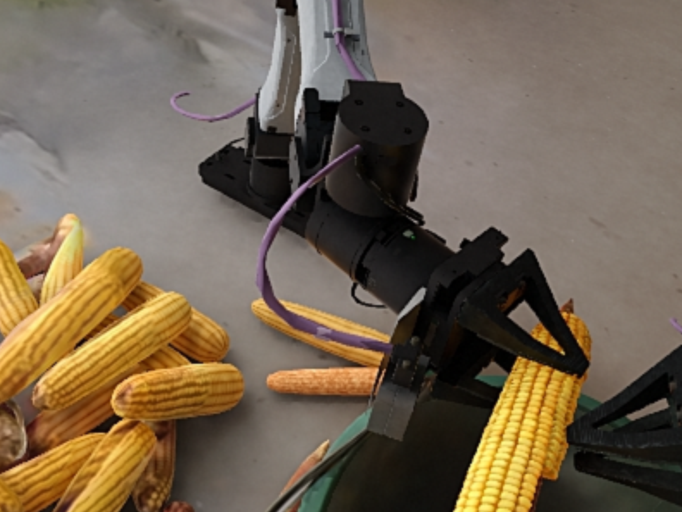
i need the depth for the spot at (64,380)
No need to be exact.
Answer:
77 centimeters from the camera.
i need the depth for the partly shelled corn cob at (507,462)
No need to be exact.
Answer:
42 centimeters from the camera.
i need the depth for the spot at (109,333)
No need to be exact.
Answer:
80 centimeters from the camera.
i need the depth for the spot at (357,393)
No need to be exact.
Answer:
88 centimeters from the camera.
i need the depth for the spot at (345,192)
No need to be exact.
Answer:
50 centimeters from the camera.
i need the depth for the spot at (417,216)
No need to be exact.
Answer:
54 centimeters from the camera.
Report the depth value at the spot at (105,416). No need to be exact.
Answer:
It's 81 centimeters away.
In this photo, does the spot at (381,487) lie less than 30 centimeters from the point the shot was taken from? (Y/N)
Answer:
N.
